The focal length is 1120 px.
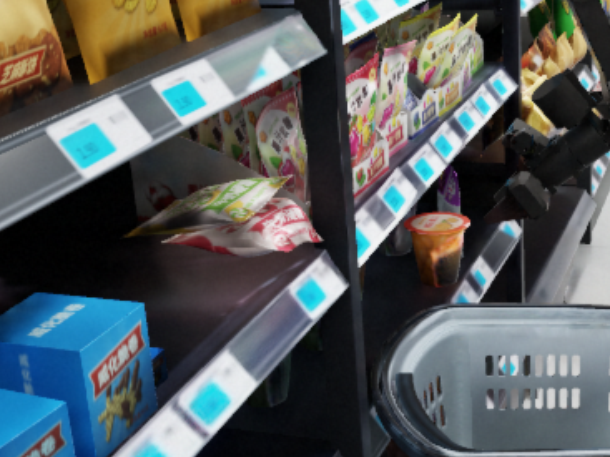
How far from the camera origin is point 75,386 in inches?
28.05

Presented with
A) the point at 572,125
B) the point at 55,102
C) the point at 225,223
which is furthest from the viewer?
the point at 572,125

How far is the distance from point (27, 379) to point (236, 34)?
0.324 meters

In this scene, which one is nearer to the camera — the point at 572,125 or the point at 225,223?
the point at 225,223

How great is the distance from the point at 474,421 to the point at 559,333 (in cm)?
15.5

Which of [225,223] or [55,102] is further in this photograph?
[225,223]

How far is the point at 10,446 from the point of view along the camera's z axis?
0.629 meters

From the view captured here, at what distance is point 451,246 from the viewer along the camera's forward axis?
58.96 inches

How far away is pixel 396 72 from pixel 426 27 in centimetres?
20.6

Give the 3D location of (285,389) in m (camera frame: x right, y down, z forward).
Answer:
(-0.022, 0.177, 1.242)

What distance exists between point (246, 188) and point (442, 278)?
22.58 inches

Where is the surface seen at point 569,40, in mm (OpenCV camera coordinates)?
(563, -401, 2355)

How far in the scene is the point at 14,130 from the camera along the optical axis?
2.087ft

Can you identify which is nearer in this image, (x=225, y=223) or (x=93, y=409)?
(x=93, y=409)

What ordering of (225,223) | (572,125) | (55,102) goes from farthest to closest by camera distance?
1. (572,125)
2. (225,223)
3. (55,102)

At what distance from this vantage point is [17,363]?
72.5 cm

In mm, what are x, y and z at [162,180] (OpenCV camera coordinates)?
(-142, -48, 1136)

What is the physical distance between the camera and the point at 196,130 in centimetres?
113.6

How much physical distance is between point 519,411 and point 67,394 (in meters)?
0.796

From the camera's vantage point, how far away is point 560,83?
1.492m

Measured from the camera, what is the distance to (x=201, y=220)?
0.975 m

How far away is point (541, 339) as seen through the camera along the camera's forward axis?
53.59 inches

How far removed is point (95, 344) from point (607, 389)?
2.739 ft
